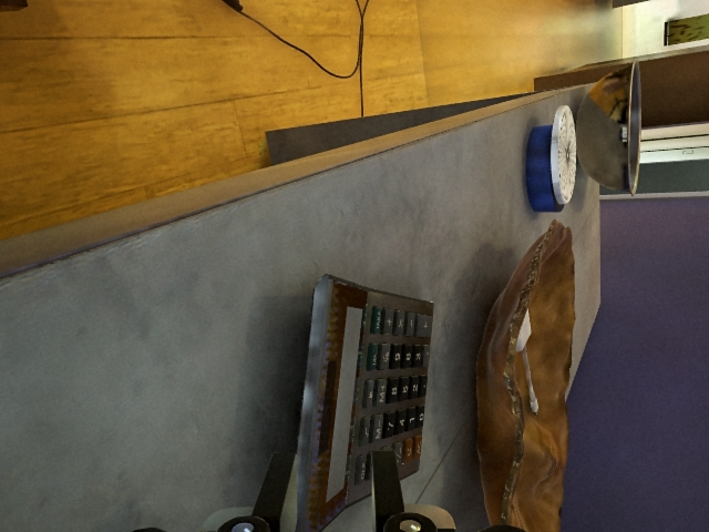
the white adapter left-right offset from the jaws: Right by 156 millimeters.
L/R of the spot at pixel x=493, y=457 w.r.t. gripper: Right.
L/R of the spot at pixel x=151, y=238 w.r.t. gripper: Left.
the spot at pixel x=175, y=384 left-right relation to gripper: Left.
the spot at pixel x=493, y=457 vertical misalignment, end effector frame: Down by 98 millimeters.
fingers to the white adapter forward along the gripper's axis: 297 millimeters.
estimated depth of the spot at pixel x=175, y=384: 167 millimeters.
